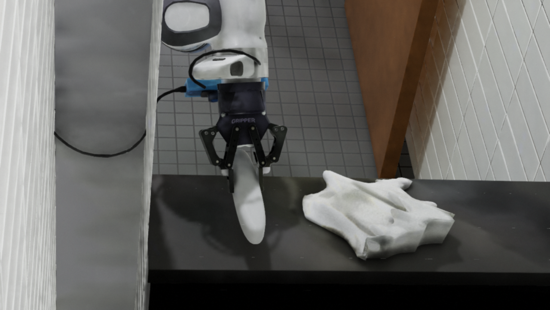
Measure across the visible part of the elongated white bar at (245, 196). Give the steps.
True span ~ 4.5 cm
Endpoints: (233, 199), (261, 193)
Apparent span = sqrt((261 - 233)**2 + (199 - 193)**2) = 29 px
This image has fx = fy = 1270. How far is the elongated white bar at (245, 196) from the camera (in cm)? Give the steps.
Distance = focal length * true span / apparent span = 1270 * 4.5 / 29 = 197.1 cm
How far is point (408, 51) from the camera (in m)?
3.147
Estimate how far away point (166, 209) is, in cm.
203.9
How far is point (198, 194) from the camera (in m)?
2.073
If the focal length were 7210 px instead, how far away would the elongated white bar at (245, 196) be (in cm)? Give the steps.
Distance = focal length * true span / apparent span = 7210 * 4.5 / 29 = 1118.8 cm
